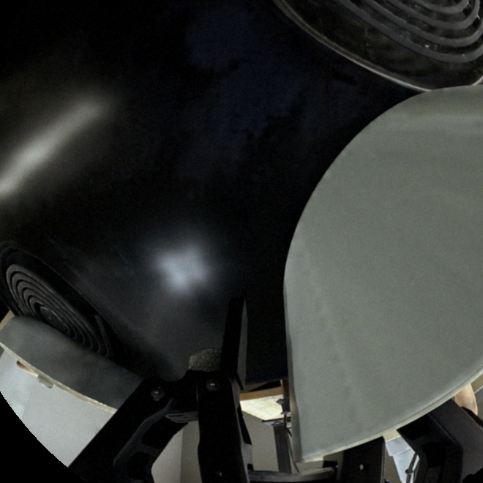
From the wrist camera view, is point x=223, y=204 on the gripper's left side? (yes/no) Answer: yes
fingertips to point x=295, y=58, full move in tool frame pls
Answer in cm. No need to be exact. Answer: 1 right, 11 up, 5 forward
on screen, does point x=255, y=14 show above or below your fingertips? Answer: above
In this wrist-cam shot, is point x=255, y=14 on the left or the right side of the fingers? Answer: left
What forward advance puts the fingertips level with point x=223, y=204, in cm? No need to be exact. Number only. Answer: 4
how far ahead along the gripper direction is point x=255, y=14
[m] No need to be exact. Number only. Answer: 0.05
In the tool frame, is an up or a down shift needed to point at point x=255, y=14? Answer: up
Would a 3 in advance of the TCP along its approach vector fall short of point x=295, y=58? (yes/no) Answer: no
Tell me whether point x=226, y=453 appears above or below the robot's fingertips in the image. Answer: below
